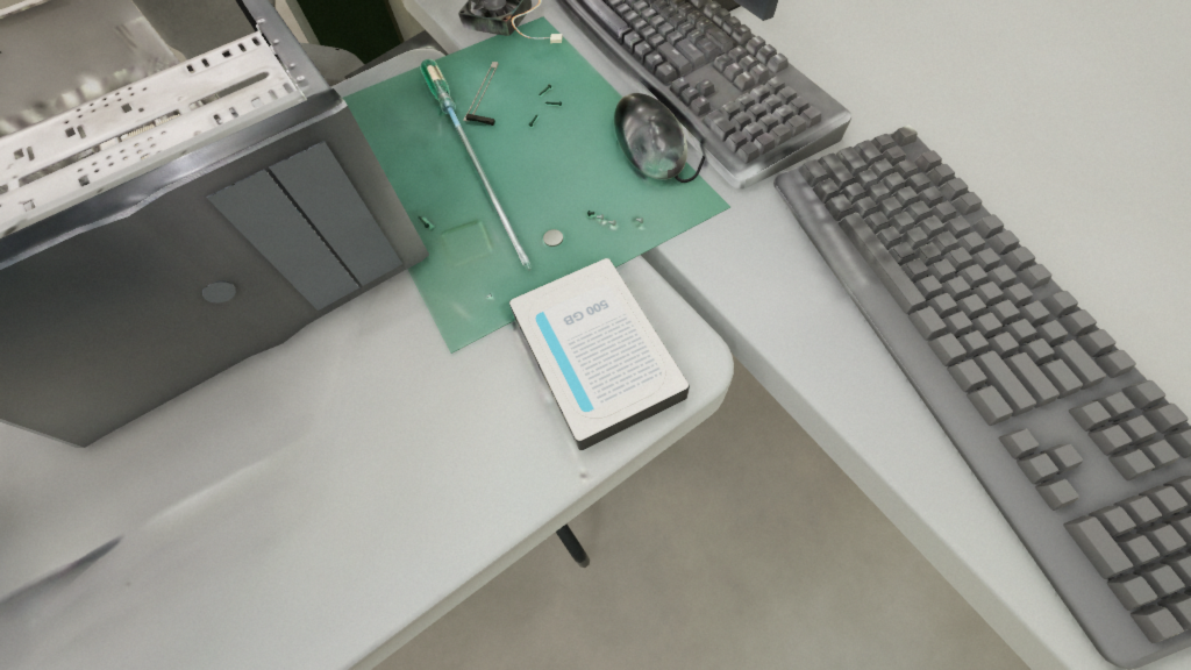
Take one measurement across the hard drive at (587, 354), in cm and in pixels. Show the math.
Actual size ≈ 10.0 cm
Opposite edges: (543, 377), (649, 323)
Apparent size = √((649 - 543)² + (377 - 323)²) = 119 px
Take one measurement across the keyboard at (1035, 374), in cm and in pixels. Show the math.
Actual size ≈ 14.8 cm
Opposite edges: (948, 436), (1101, 329)
Apparent size = √((1101 - 948)² + (436 - 329)²) = 187 px
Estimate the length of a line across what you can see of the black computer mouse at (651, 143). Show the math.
Actual size ≈ 6.7 cm
Opposite edges: (628, 160), (679, 123)
Apparent size = √((679 - 628)² + (160 - 123)²) = 63 px
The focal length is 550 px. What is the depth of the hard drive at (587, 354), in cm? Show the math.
Distance = focal length · actual size / apparent size = 550 · 10.0 / 119 = 46.2 cm
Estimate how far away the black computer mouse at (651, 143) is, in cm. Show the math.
Distance = focal length · actual size / apparent size = 550 · 6.7 / 63 = 58.5 cm
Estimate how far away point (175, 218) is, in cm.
37.3
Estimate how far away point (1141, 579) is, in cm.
34.6
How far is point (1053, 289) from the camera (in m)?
0.45
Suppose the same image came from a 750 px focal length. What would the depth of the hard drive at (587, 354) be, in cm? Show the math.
Distance = focal length · actual size / apparent size = 750 · 10.0 / 119 = 63.0 cm
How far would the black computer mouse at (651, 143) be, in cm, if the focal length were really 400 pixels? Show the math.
Distance = focal length · actual size / apparent size = 400 · 6.7 / 63 = 42.5 cm
